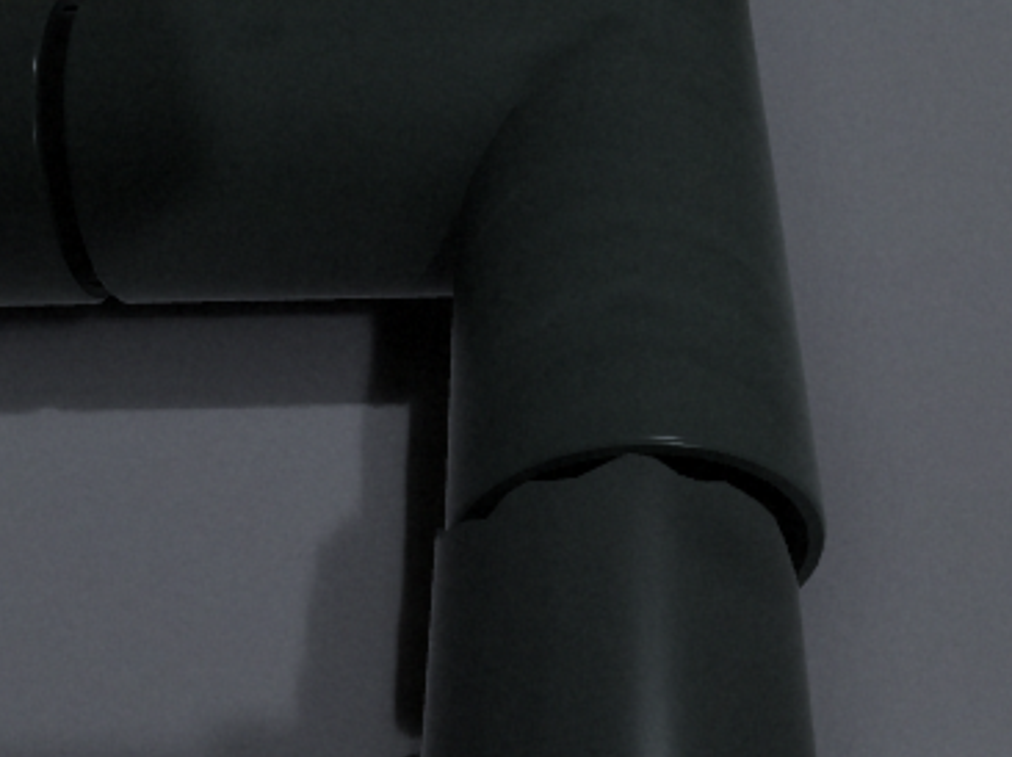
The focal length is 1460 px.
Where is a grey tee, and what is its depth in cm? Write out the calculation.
Position in the image: (474, 169)
Endpoints: (69, 257), (771, 150)
Span in the image = √((771 - 69)² + (257 - 150)²) = 710 px
True span ≈ 6.7 cm
Depth = focal length × true span / span in the image = 1460 × 6.7 / 710 = 13.8 cm
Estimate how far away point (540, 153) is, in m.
0.129
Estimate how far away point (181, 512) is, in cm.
14.3
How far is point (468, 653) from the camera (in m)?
0.096
